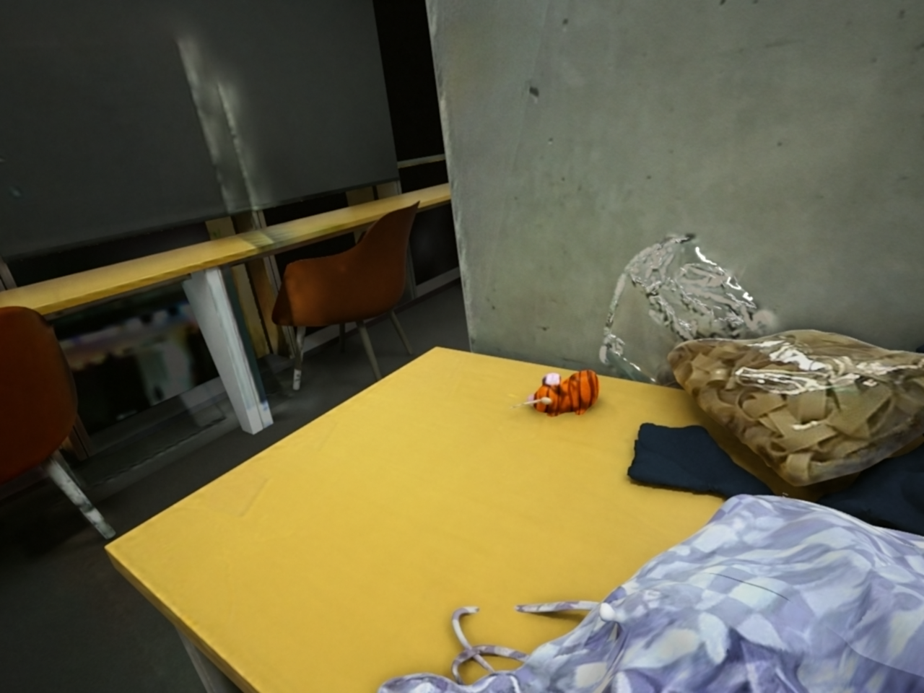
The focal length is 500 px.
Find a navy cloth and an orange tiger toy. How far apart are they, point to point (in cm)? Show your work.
Navy cloth: pixel (660, 458), depth ≈ 42.0 cm
Orange tiger toy: pixel (580, 386), depth ≈ 51.8 cm
Difference in the image plane ≈ 6.9 cm
Depth difference = 51.8 - 42.0 = 9.8 cm
Total distance = √(difference in the image plane² + depth difference²) = √(6.9² + 9.8²) = 12.0 cm
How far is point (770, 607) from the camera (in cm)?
21.0
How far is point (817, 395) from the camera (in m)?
0.370
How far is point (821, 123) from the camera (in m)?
0.403
